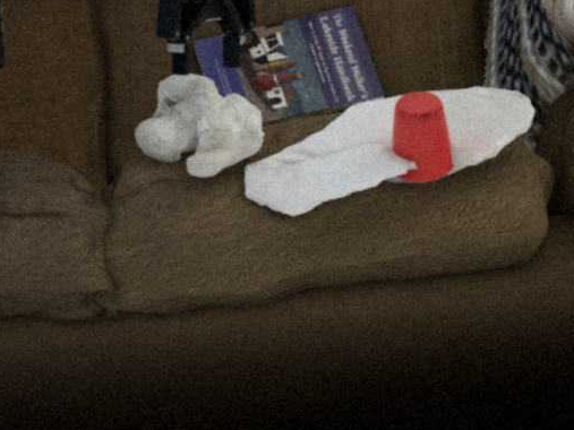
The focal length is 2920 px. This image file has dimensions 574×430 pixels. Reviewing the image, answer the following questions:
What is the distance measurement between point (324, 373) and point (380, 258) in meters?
0.23

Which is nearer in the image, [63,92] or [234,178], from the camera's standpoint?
[234,178]

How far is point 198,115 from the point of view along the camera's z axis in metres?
3.44

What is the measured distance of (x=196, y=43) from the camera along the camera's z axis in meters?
3.98

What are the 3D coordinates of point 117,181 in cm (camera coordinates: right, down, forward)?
(-20.0, -3.9, 343.9)

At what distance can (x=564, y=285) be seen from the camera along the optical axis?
345.4 centimetres

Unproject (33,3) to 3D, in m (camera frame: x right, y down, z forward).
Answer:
(-0.348, -0.290, 4.012)

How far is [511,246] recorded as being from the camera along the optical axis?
3.39m

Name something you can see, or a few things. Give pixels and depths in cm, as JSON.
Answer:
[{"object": "white fluffy toy", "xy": [229, 134], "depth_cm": 339.6}, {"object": "white cloth", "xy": [327, 165], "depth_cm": 338.5}, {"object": "couch", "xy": [49, 246], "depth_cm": 333.7}, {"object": "red cup", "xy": [427, 138], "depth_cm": 335.8}]

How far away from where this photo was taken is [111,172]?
153.59 inches

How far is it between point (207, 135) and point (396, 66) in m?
0.65

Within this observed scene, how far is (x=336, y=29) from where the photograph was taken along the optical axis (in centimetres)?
400.1

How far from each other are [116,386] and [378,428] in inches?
14.17

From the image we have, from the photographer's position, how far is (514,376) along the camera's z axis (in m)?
3.59

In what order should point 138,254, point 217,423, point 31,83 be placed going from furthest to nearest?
point 31,83, point 217,423, point 138,254

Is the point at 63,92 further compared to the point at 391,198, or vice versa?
the point at 63,92

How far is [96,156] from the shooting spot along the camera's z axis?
389.1 centimetres

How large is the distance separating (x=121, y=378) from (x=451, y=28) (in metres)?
0.81
